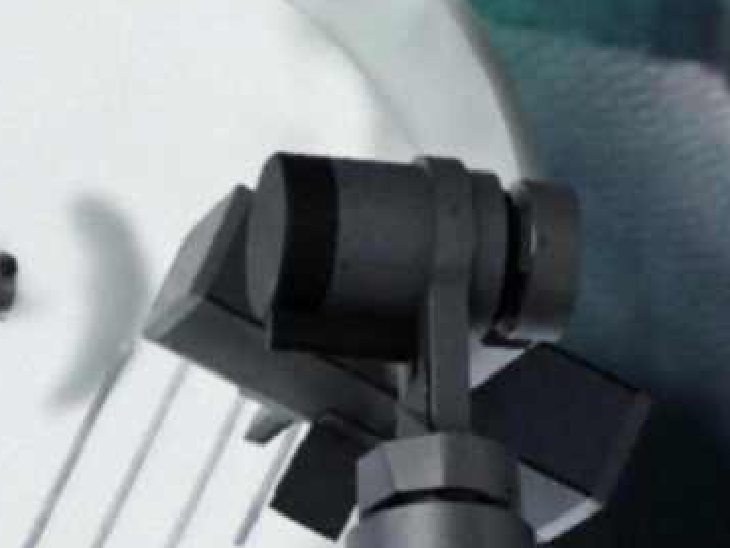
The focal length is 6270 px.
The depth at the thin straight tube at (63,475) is 2.32 meters.
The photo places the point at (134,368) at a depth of 2.34 meters.
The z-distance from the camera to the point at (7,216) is 2.37 meters.
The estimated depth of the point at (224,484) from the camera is 2.33 meters.
